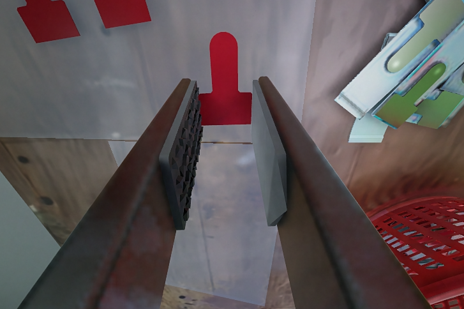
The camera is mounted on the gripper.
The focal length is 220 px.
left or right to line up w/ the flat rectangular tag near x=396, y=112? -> right
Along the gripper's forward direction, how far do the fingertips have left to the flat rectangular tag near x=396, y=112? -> 1.0 inches
